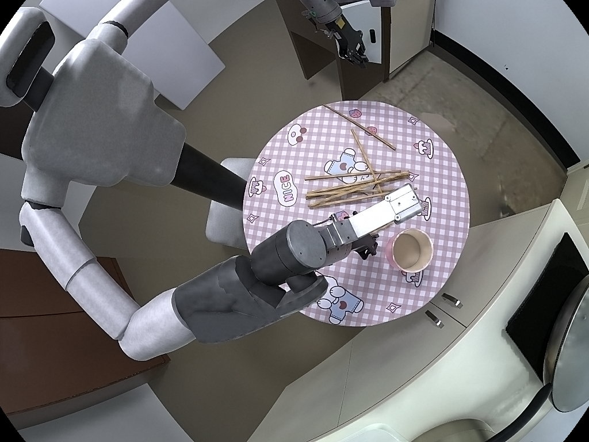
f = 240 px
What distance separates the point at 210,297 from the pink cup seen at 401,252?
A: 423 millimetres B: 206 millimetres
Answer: A
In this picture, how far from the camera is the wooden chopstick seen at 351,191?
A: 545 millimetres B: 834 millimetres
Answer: A
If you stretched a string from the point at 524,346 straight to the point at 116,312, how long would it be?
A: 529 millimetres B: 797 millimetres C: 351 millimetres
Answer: B
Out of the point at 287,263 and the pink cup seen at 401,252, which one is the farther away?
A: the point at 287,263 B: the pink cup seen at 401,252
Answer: B
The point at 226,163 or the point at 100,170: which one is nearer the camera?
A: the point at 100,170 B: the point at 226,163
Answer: A
